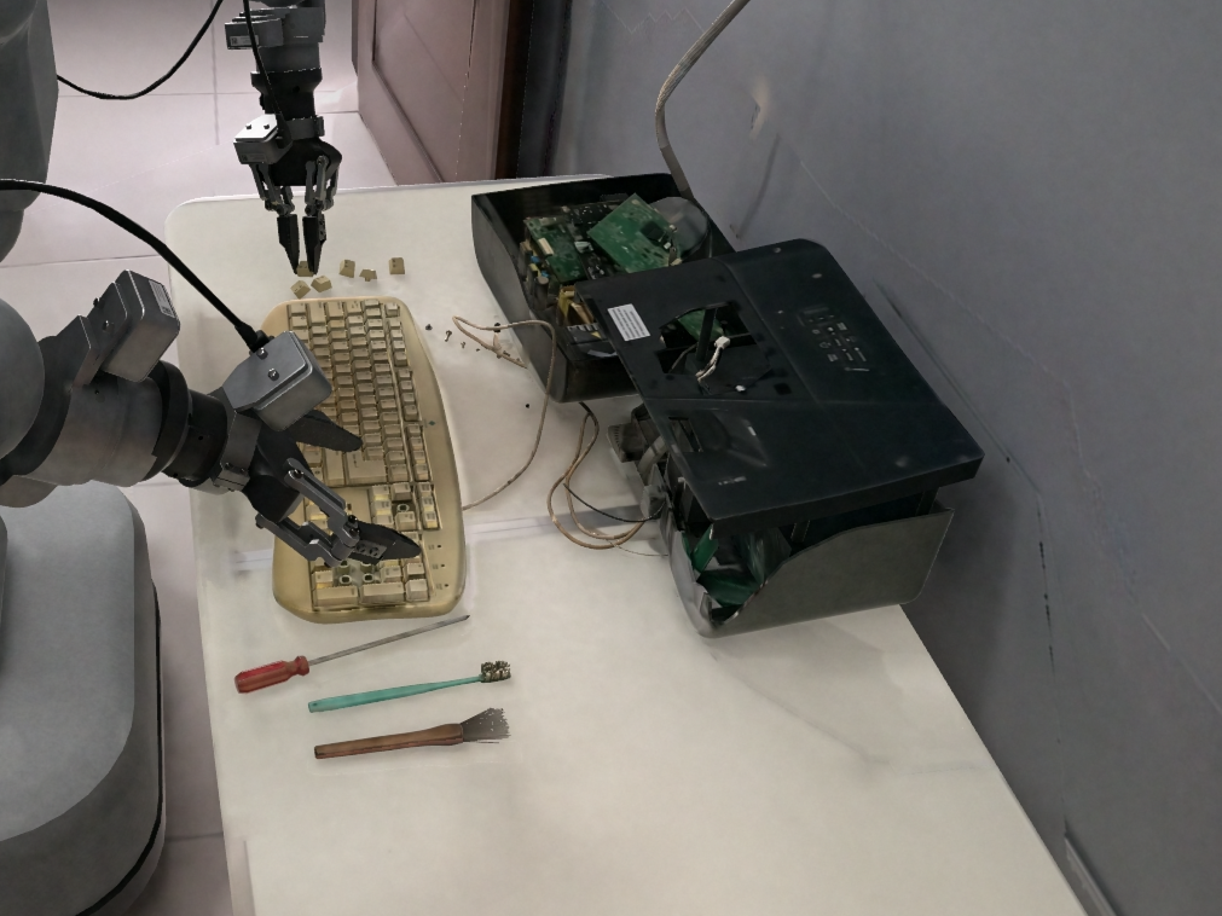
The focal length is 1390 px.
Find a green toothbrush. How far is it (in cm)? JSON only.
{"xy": [347, 701], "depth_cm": 108.3}
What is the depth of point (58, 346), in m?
0.714
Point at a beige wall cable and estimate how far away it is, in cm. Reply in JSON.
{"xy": [672, 80], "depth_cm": 136.3}
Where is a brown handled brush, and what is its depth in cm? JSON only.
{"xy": [444, 735], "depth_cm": 105.6}
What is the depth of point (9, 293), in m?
2.346
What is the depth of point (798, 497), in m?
1.053
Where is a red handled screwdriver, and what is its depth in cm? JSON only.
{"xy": [248, 685], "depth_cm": 107.8}
